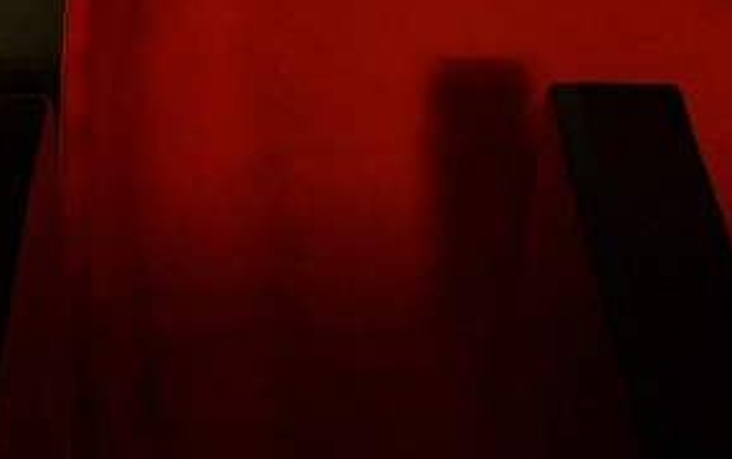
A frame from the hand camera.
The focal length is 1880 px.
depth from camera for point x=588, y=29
0.130 metres
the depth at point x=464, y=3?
0.131 metres
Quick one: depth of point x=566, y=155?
0.090 metres
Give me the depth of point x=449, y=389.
0.120 metres
